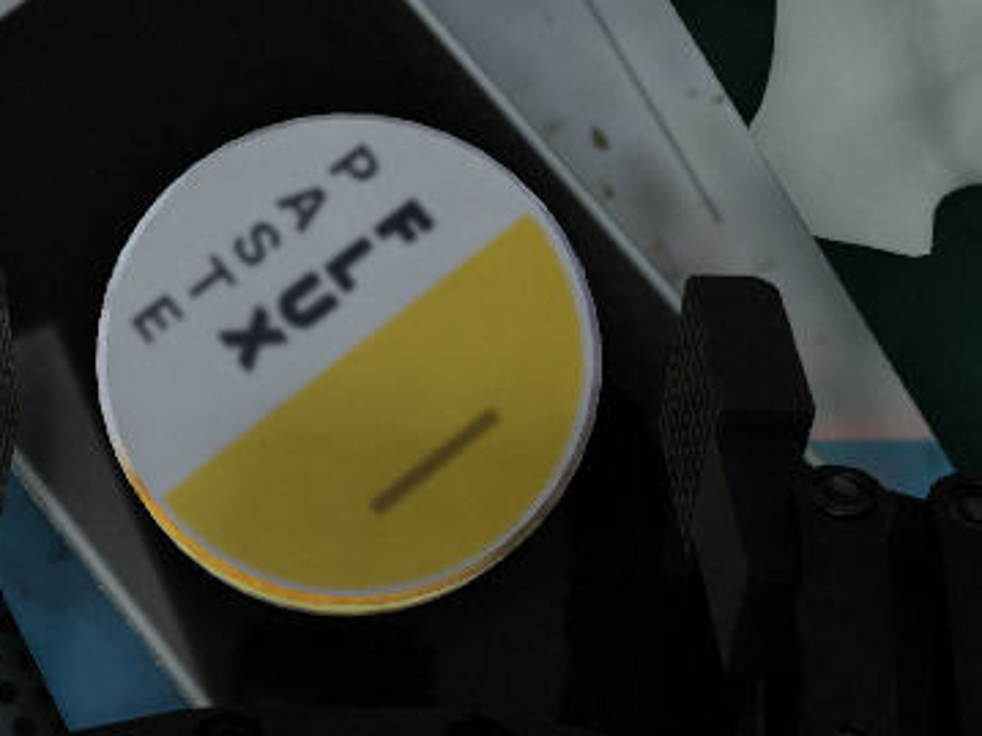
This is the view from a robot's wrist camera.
How far forward, along the gripper's axis, is pixel (x=630, y=329) from the tips of the jaws?
=> 2.3 cm
What direction, left or right, puts the gripper in line with pixel (x=507, y=389)?
=> right
Relative to the gripper, how far over to the left or right is pixel (x=91, y=436)?
=> 2.5 cm to the left
